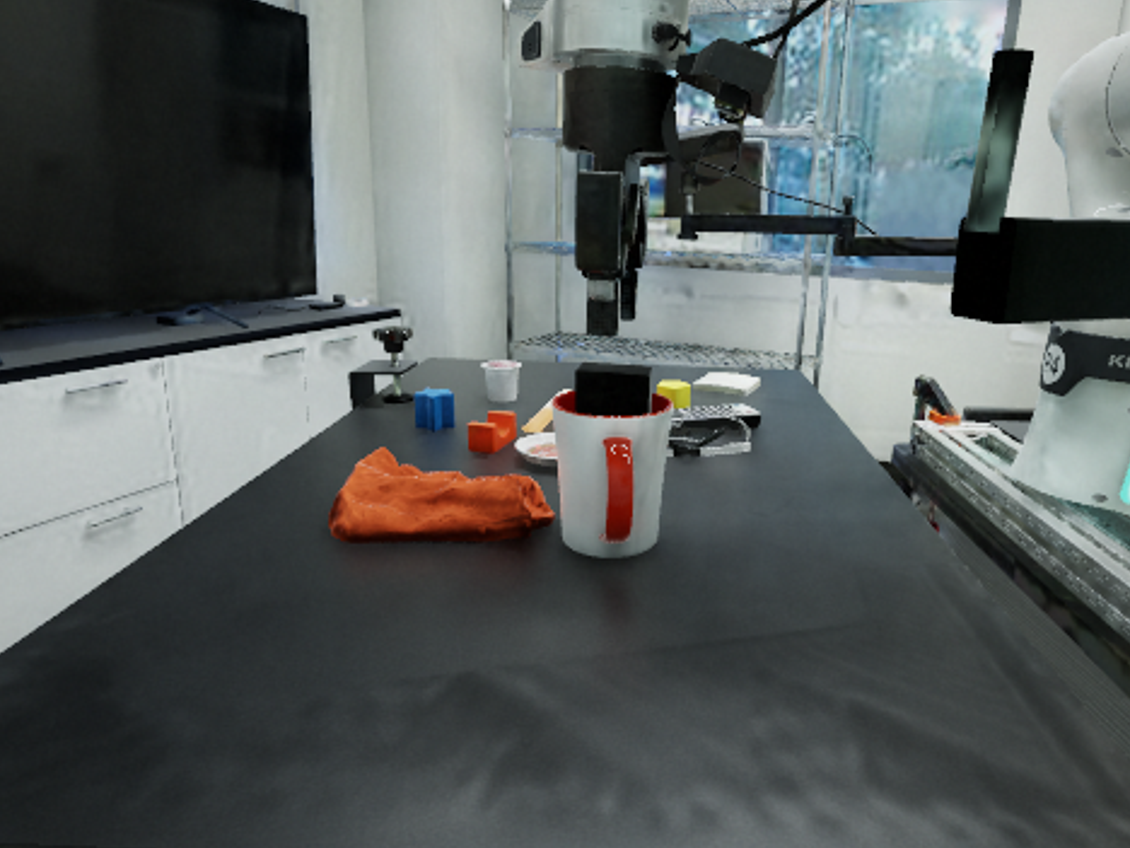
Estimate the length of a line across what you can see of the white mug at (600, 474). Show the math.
Actual size ~ 7.7 cm
Endpoints: (558, 473), (663, 476)
Apparent size = sqrt((663 - 558)**2 + (476 - 473)**2) = 105 px
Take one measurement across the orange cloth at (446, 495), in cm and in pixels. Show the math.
Actual size ~ 16.0 cm
Endpoints: (338, 495), (543, 495)
Apparent size = 543 - 338 = 205 px
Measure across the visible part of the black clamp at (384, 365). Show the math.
Actual size ~ 7.2 cm
Endpoints: (357, 368), (417, 362)
Apparent size = sqrt((417 - 357)**2 + (368 - 362)**2) = 60 px
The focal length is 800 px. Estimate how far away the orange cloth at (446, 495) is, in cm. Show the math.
Depth = focal length * actual size / apparent size = 800 * 16.0 / 205 = 62.4 cm
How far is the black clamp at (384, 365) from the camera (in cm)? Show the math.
Depth = focal length * actual size / apparent size = 800 * 7.2 / 60 = 96.0 cm
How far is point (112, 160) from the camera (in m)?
1.936
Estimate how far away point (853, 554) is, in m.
0.608
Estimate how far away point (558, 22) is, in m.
0.497
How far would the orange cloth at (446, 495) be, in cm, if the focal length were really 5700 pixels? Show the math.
Depth = focal length * actual size / apparent size = 5700 * 16.0 / 205 = 444.9 cm
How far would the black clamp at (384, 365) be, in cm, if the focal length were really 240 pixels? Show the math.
Depth = focal length * actual size / apparent size = 240 * 7.2 / 60 = 28.8 cm
